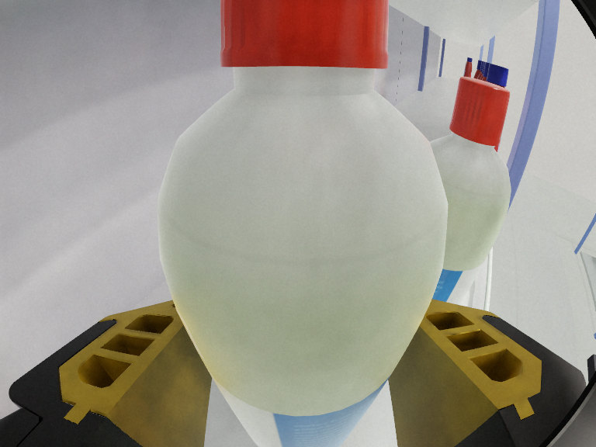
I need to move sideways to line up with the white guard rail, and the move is eight inches right.
